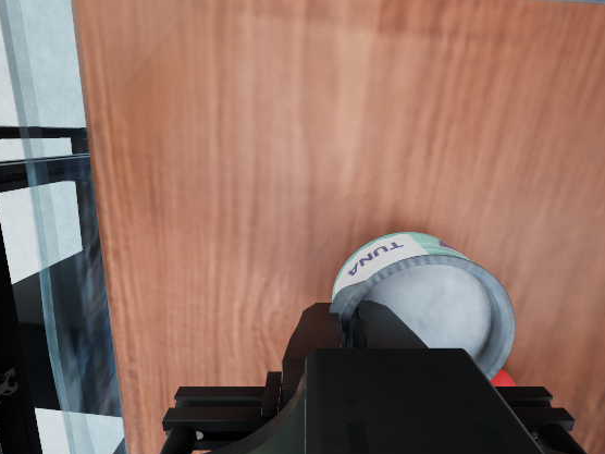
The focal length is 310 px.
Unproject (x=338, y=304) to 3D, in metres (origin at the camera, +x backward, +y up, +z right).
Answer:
(-0.111, -0.028, 0.013)

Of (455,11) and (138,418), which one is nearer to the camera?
(455,11)

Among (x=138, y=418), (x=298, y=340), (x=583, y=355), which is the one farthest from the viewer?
(x=138, y=418)

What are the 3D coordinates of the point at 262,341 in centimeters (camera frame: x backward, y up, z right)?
(-17.5, -6.5, -2.2)

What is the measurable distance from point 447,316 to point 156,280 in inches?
5.70

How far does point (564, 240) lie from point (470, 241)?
44 mm

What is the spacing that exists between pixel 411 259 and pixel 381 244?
0.86 inches

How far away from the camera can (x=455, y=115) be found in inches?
5.28

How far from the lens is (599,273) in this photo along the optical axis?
0.150m

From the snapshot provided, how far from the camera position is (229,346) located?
17.8 centimetres

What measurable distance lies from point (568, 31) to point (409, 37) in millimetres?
63

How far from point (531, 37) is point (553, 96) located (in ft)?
0.085

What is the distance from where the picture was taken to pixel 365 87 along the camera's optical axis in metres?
0.134

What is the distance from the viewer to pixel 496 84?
13.0 centimetres

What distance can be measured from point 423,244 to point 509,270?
0.069m

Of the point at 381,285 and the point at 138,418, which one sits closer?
the point at 381,285

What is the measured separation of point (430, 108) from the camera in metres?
0.134

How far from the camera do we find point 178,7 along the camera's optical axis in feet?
0.425

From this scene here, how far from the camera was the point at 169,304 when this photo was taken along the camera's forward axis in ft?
0.565

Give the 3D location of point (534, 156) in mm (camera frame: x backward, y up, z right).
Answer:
(-137, 32, 105)

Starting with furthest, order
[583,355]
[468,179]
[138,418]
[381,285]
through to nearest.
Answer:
[138,418] > [583,355] > [468,179] > [381,285]

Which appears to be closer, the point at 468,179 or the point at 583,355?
the point at 468,179

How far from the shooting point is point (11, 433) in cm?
25.3
